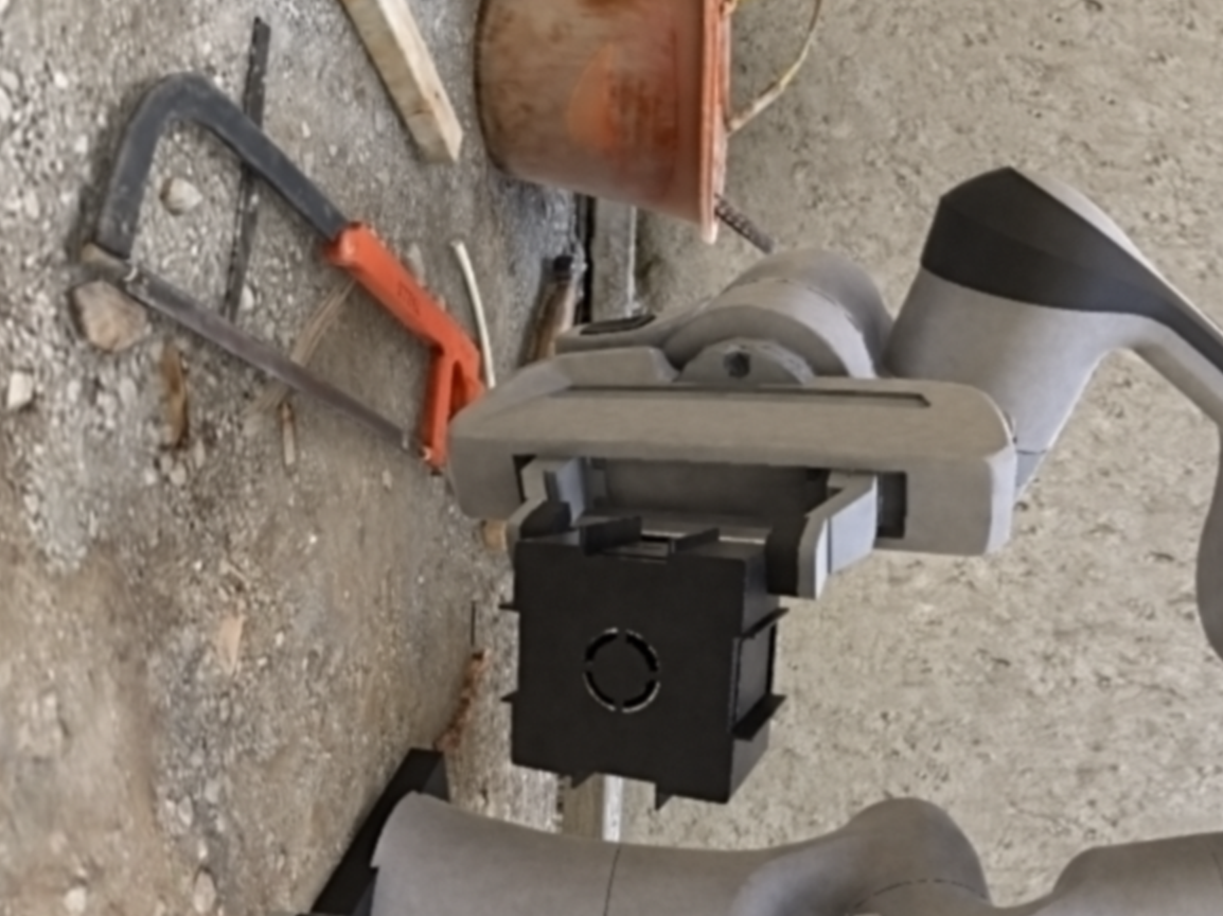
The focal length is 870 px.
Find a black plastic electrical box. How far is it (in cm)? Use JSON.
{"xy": [729, 653], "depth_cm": 21.3}
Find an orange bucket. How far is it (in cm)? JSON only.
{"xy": [595, 74], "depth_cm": 58.2}
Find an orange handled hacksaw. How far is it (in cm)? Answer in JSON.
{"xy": [440, 334], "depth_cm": 55.4}
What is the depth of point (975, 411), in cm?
26.8
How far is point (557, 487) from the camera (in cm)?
28.6
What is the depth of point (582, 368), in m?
0.34
